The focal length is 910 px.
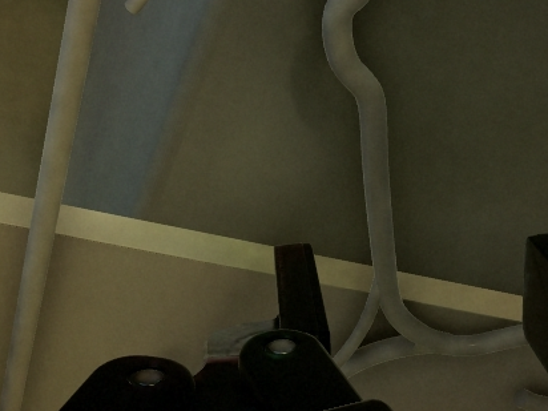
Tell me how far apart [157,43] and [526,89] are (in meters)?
0.126

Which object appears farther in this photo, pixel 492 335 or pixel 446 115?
pixel 492 335

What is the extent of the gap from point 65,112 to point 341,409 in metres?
0.149

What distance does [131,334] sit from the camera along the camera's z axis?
30.9cm

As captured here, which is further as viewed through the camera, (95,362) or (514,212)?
(95,362)

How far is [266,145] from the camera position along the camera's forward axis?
0.271 metres

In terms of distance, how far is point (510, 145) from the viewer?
0.277m

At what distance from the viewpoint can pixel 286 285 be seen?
151 mm

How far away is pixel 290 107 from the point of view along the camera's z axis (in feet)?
0.857

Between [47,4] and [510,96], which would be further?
[47,4]

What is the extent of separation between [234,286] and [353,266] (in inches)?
1.65

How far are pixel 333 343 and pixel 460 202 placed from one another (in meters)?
0.069

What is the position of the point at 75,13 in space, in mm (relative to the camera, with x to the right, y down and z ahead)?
(-47, -45, 212)

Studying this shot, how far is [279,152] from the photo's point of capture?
0.273m

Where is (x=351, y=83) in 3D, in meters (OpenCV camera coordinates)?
(0.020, -0.031, 0.232)

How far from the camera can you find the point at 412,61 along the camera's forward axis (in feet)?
0.829

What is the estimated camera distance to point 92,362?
1.046ft

